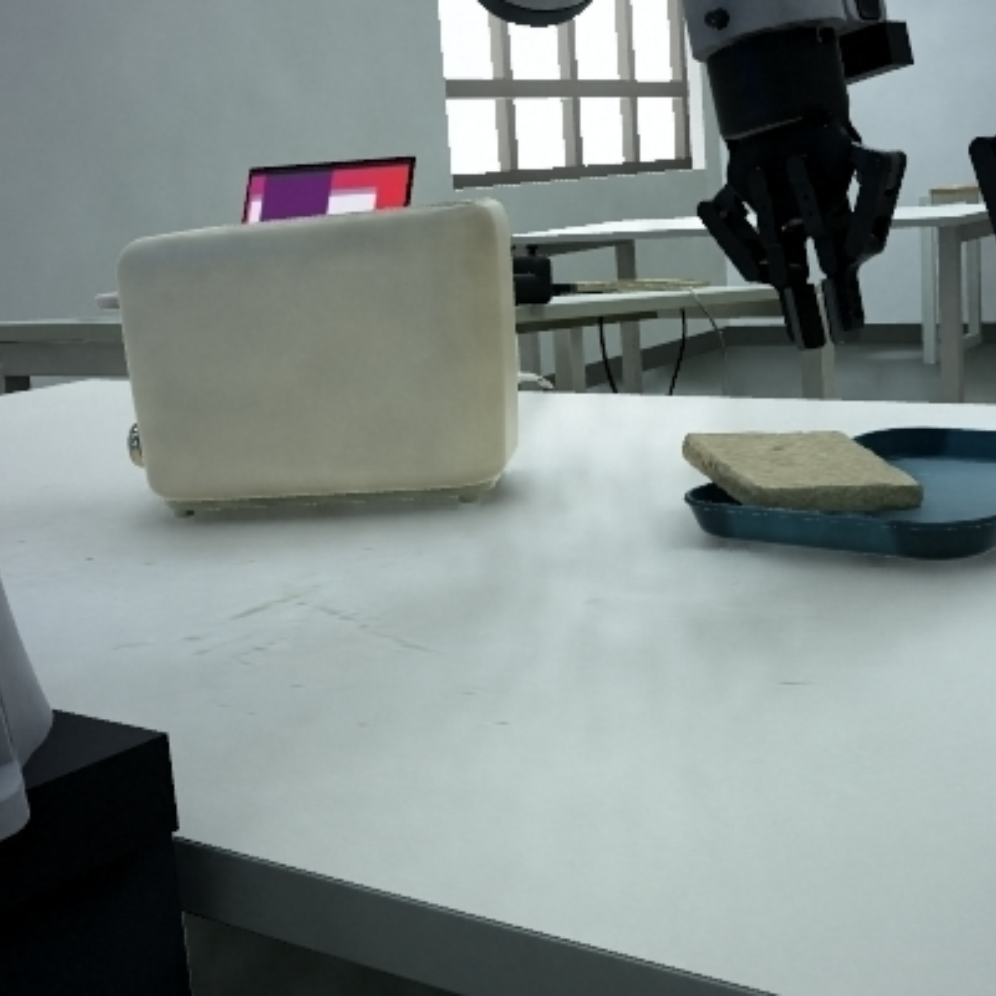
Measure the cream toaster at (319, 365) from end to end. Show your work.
Physical size ≈ 22.2 cm
Opposite edges: (129, 384), (515, 346)
Size in the image = √((515 - 129)² + (384 - 346)²) = 388 px
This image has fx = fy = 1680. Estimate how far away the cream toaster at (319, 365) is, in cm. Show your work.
Depth = focal length · physical size / size in the image = 1680 · 22.2 / 388 = 96.1 cm
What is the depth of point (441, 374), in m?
0.936
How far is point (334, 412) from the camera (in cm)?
94.6
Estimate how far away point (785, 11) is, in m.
0.909
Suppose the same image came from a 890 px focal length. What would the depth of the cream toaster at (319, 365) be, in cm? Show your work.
Depth = focal length · physical size / size in the image = 890 · 22.2 / 388 = 50.9 cm
